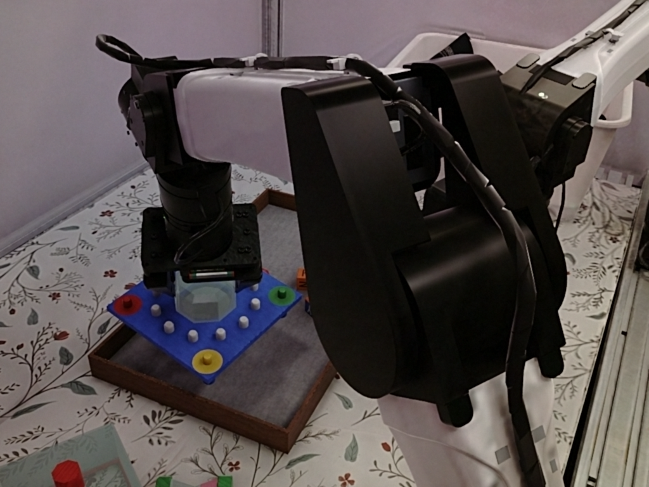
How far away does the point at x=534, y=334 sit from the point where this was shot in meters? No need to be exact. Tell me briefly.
The depth at the point at x=534, y=334 is 0.27 m.
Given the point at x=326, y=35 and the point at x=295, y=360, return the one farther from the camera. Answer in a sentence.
Between the point at x=326, y=35 and the point at x=295, y=360, the one lying at greater depth is the point at x=326, y=35.
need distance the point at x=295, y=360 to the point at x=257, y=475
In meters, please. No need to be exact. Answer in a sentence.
The point at x=295, y=360 and the point at x=257, y=475 sit about 0.14 m from each other.
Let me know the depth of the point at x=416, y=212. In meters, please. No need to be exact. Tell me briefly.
The point at x=416, y=212 sits 0.25 m from the camera.
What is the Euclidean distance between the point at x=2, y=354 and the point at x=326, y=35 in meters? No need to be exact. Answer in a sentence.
The point at x=326, y=35 lies at a distance from the point at x=2, y=354 of about 0.85 m.
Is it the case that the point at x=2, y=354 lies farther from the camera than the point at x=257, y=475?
yes
